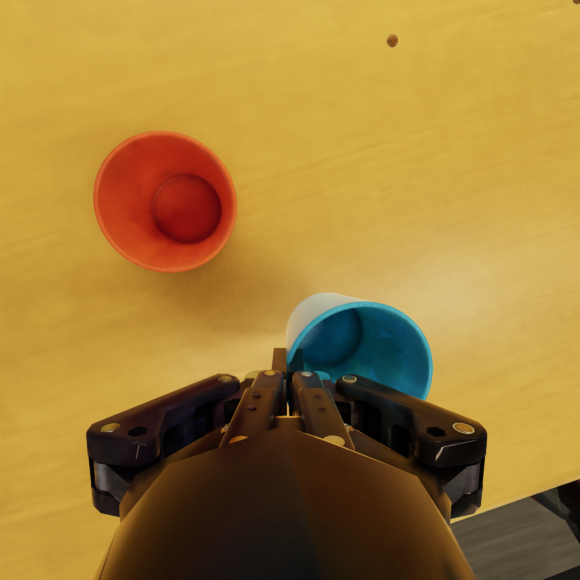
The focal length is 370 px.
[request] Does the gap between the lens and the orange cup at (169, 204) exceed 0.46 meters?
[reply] Nope.
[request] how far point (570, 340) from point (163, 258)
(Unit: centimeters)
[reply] 37.8 centimeters.
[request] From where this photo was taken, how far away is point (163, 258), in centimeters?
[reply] 23.4 centimeters.
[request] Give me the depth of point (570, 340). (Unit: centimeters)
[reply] 35.5 centimeters.
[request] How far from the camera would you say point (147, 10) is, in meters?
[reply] 0.262 meters.
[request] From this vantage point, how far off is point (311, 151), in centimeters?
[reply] 29.4 centimeters.
